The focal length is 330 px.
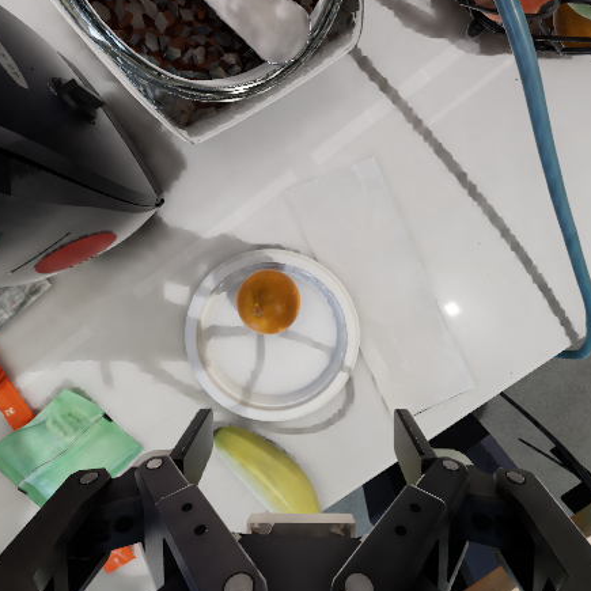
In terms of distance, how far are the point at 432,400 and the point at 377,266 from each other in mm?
134

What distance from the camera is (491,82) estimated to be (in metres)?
0.249

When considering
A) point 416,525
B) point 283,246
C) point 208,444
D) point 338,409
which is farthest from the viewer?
point 338,409

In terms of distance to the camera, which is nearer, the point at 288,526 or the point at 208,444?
the point at 288,526

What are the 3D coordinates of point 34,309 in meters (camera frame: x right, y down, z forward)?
(-0.234, 0.009, 0.309)

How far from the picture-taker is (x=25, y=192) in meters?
0.144

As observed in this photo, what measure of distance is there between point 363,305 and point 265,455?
15.6 cm

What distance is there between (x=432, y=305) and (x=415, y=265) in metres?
0.039

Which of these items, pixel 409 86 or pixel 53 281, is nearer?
pixel 409 86

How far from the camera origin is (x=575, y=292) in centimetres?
28.3

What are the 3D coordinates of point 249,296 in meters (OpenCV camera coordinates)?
(-0.034, -0.001, 0.252)

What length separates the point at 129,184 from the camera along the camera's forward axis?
0.705 ft

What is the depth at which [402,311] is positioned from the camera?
0.959 ft

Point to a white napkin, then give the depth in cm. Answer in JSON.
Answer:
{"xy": [333, 204], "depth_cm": 27.5}

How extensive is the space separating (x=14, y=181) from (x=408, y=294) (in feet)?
0.884

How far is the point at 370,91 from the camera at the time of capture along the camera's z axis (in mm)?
255

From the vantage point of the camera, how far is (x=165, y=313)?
30.4 centimetres

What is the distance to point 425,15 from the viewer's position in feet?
0.788
